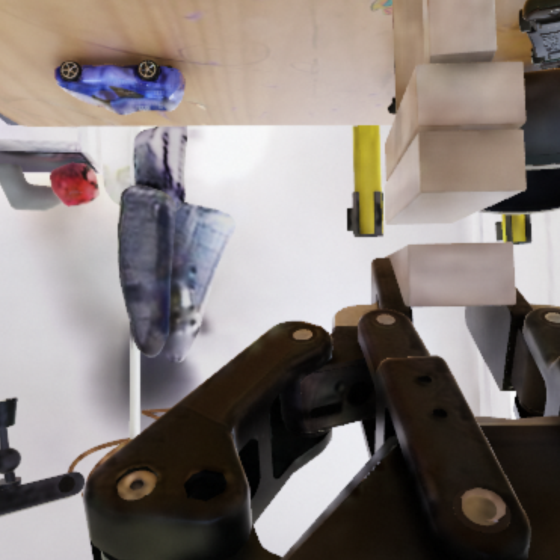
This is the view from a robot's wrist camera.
Estimate depth: the short wooden building plank located at (436, 168). Measure in centimetres. Format: JSON
Answer:
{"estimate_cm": 12.9}
If I drew a straight line from the support wooden plank located at (453, 35) to the short wooden building plank located at (436, 168), how long would it be? Measure in centimetres. Format: JSON
Answer:
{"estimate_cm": 2.9}
How far away does the support wooden plank located at (453, 35) sit from the point where this was shot? Measure in centimetres. Format: JSON
Answer:
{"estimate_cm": 12.0}
20 centimetres: is the surface at (495, 116) farther than that from the camera? Format: JSON
Answer:
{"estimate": false}
Looking at this photo, what's the depth of the surface at (356, 415)? Measure in centimetres. Format: JSON
Answer:
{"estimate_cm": 12.6}
So which is further, the surface at (165, 331) or the surface at (530, 391)? Format: JSON
Answer:
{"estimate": "surface at (165, 331)"}
Estimate how far from the lens the surface at (417, 71) is. Measure in centimetres. Format: JSON
Answer:
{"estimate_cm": 12.5}
